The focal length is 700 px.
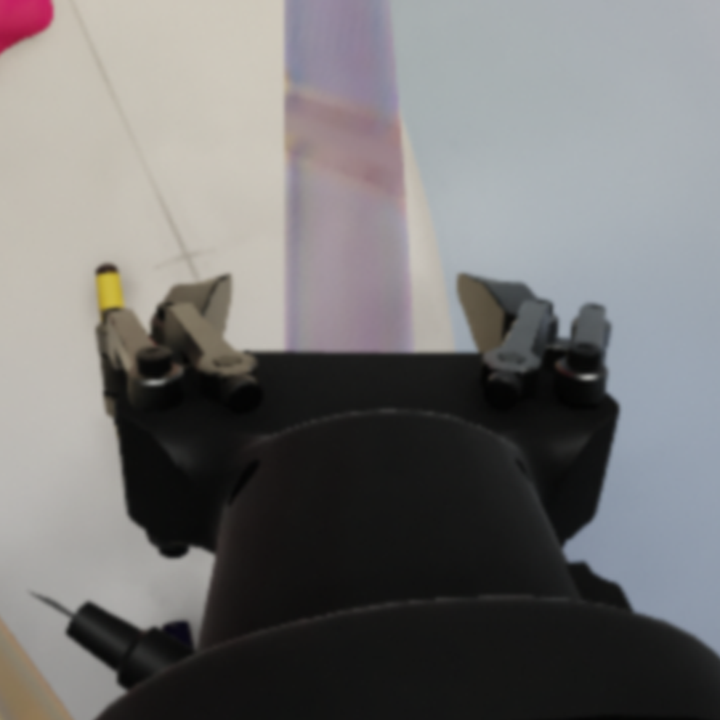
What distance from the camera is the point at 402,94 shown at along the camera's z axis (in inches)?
11.99

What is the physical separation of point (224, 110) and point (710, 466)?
27.2 cm

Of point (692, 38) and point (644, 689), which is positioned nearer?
point (644, 689)

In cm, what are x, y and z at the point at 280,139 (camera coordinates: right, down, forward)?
(-3.5, -9.7, 29.5)

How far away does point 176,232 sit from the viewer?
0.28 metres

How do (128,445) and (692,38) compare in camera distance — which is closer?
(128,445)

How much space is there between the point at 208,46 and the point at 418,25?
104mm

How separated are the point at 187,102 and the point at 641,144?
21.8 cm

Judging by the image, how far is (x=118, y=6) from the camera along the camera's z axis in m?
0.30

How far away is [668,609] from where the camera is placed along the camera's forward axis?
0.27 metres

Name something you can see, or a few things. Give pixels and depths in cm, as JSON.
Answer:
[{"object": "tan curved ruler", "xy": [14, 670], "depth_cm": 24.7}]

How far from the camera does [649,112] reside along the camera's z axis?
31.2cm

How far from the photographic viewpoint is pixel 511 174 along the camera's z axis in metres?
0.30

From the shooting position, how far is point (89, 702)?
0.818ft

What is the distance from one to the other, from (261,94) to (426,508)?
267mm

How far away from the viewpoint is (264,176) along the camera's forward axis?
291 mm

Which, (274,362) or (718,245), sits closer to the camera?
(274,362)

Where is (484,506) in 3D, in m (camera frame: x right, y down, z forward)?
(0.014, 0.017, 0.077)
